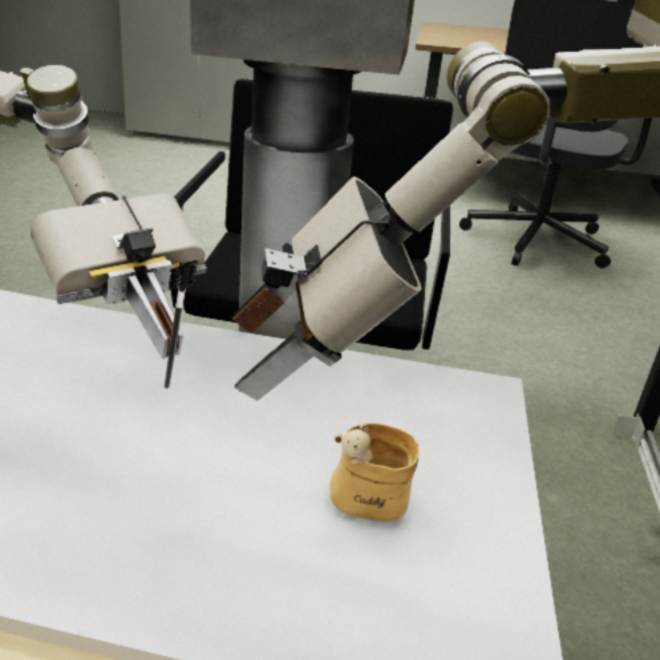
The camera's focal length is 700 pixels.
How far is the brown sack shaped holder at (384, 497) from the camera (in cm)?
70.0
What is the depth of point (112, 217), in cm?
68.8
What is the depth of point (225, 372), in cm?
92.5
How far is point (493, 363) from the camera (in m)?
2.212
